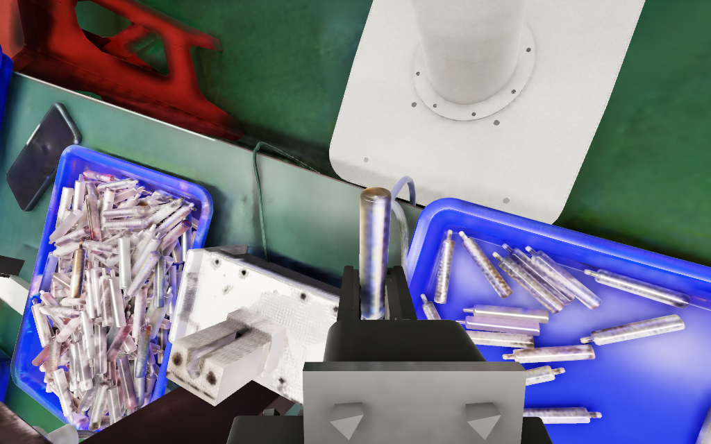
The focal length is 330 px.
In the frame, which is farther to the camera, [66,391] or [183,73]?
[183,73]

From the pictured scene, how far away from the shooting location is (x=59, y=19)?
2.675 ft

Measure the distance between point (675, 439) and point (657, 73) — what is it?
1011 millimetres

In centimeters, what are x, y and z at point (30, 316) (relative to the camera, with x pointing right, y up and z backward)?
(-44.8, -13.1, -45.4)

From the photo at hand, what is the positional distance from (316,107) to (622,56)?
0.88 metres

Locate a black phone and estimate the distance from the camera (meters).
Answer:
(28, 167), 0.500 meters

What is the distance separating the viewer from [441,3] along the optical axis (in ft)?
1.34

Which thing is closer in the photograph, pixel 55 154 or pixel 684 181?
pixel 55 154

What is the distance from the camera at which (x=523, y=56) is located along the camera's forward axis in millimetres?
681

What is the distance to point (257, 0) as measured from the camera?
4.244 ft

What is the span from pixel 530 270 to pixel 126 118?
1.684 ft

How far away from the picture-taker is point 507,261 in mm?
272

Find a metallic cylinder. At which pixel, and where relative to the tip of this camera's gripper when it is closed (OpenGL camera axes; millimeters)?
[371,207], offset (-2, 29, 28)

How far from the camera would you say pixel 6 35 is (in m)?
0.76

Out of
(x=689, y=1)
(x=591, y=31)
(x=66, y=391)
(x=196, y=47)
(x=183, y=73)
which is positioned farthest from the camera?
(x=196, y=47)

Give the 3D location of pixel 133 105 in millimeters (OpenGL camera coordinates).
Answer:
(-672, 352, -997)

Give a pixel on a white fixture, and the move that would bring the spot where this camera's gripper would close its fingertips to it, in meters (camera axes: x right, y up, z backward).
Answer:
(258, 340), offset (-0.084, -0.069, -0.125)

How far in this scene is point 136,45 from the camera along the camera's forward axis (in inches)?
48.63

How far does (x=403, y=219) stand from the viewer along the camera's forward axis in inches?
11.73

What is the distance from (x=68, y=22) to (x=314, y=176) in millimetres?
954
